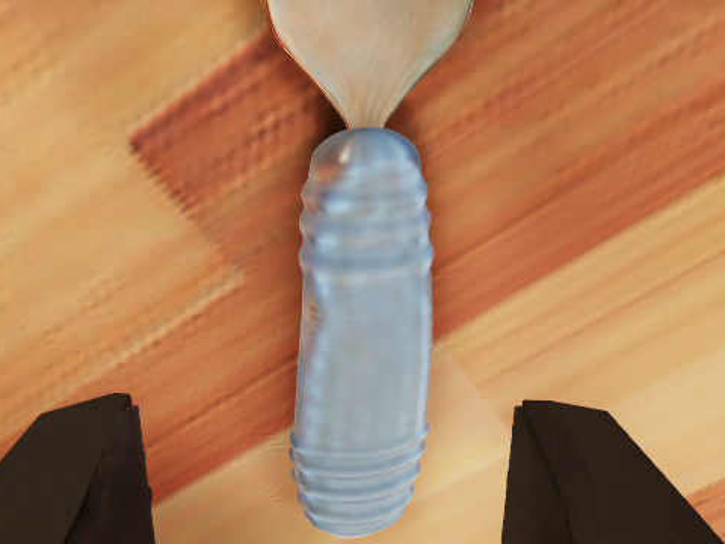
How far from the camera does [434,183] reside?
12.4 centimetres

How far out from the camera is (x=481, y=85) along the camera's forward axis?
0.383ft

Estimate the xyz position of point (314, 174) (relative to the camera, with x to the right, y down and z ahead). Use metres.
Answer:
(-0.007, -0.014, 0.112)

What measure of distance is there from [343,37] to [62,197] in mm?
52

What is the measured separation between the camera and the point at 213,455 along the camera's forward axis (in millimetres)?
149

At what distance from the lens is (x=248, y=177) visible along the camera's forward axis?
0.12 meters

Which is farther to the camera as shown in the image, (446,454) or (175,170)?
(446,454)

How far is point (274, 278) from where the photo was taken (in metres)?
0.13

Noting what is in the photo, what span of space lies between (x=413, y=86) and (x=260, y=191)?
30 millimetres

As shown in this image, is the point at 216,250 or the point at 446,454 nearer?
the point at 216,250

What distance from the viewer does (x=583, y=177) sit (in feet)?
0.41

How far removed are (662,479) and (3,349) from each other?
0.11m

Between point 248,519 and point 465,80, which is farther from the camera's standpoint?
point 248,519

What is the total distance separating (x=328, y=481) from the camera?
13.5cm

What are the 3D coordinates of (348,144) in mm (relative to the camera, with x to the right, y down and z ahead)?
(-2, -18, 110)

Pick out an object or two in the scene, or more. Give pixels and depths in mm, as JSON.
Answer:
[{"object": "spoon", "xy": [381, 328], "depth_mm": 117}]

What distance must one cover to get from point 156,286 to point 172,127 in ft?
0.09

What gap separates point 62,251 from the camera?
5.06 inches
